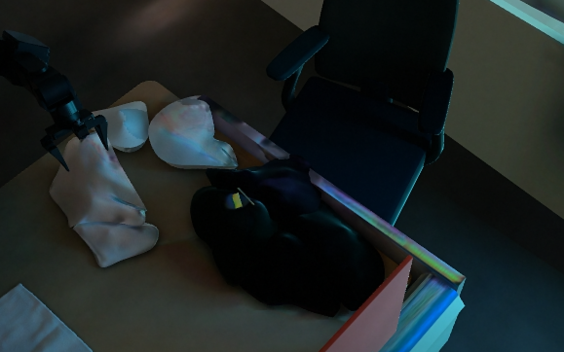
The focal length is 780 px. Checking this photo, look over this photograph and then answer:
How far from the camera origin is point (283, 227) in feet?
5.706

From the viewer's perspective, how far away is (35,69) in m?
1.676

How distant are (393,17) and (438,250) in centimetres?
89.5

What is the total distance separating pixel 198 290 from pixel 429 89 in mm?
827

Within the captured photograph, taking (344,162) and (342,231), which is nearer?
(342,231)

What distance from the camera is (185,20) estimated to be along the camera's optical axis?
3324 millimetres

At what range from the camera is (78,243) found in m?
1.804

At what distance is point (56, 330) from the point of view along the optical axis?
65.72 inches

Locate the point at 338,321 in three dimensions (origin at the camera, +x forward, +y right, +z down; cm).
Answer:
(168.4, 12.2, 31.5)

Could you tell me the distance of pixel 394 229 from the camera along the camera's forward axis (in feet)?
5.715

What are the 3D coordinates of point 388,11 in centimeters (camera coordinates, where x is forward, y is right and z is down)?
(210.5, 28.7, -44.7)

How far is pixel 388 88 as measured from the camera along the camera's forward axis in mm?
2253

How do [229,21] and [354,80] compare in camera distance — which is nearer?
[354,80]

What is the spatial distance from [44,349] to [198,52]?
181.3 cm

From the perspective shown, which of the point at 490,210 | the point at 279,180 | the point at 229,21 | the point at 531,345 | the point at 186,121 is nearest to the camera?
the point at 279,180

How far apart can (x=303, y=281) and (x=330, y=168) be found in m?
0.544

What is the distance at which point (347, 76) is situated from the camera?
7.513 feet

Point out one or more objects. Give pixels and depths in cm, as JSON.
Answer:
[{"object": "crumpled cloth", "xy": [88, 203], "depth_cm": 180.0}, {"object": "crumpled black fabric", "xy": [287, 278], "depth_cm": 168.2}]
